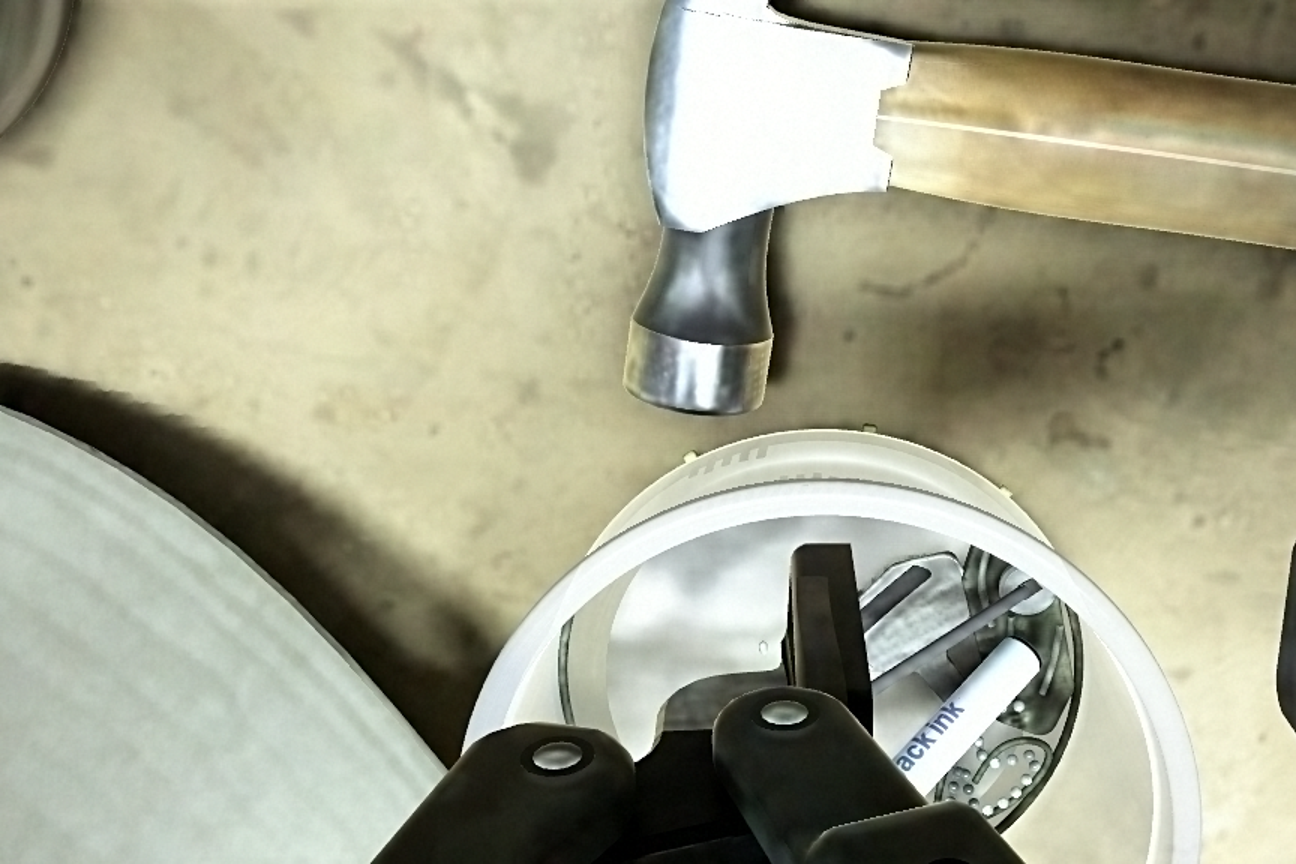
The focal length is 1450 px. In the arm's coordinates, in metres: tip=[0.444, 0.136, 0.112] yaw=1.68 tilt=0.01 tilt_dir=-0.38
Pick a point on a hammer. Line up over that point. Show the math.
Hammer: pixel (756, 149)
Where the gripper would land: (959, 369)
Offset right in the image ≈ -0.036 m
Offset up in the image ≈ 0.043 m
Image right, in the arm's axes = (cos(yaw), sin(yaw)) = (cos(1.68), sin(1.68)) = (-0.109, 0.994)
Image up, in the arm's axes = (-sin(yaw), cos(yaw)) = (-0.994, -0.109)
Move = offset right × image right + offset up × image up = -0.036 × (-0.109, 0.994) + 0.043 × (-0.994, -0.109) = (-0.039, -0.040) m
Goal = tip + move = (0.444, 0.136) + (-0.039, -0.040) = (0.405, 0.096) m
Length of the move = √((-0.039)² + (-0.040)²) = 0.056 m
Lined up before moving (within 0.02 m)? 0.056 ≥ 0.02, so no
